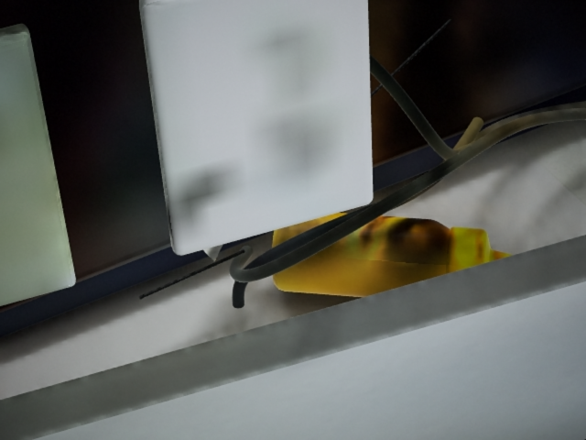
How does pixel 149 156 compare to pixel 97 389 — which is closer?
pixel 97 389

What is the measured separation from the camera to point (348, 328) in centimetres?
78.5

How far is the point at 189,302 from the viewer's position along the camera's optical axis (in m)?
0.928

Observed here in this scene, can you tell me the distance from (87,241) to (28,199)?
24.9cm

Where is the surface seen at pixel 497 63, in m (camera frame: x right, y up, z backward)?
(0.092, 0.070, -0.972)

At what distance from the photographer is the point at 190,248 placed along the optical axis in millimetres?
710

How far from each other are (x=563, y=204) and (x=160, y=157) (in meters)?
0.321

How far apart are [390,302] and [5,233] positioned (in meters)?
0.173

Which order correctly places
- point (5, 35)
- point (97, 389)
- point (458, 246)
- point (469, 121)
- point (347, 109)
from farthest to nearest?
point (469, 121) > point (458, 246) > point (97, 389) > point (347, 109) > point (5, 35)

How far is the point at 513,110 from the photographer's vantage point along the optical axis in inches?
37.97

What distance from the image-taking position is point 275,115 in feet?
2.222

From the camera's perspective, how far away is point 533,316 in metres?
0.800

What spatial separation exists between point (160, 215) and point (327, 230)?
79mm

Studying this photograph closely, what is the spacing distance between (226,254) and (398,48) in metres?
0.122

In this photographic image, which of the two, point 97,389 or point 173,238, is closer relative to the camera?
point 173,238

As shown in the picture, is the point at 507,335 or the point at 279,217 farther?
the point at 507,335

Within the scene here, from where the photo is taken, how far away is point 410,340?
30.97 inches

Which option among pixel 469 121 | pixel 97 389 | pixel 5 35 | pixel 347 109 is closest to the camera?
pixel 5 35

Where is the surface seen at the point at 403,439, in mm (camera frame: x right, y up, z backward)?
(43, -85, -831)

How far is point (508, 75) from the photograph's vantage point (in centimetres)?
97.0

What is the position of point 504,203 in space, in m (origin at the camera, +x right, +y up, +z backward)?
(0.094, 0.008, -0.957)

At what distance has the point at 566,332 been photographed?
814 millimetres

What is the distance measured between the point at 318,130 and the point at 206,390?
12.7 centimetres
